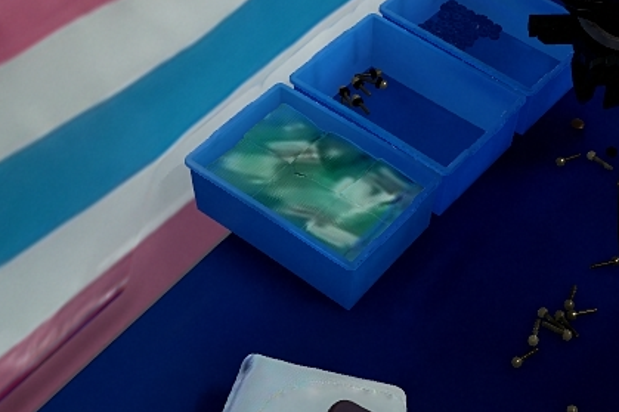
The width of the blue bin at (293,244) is 101 millimeters.
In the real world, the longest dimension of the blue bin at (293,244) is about 142 millimeters.
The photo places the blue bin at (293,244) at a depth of 756 millimeters.
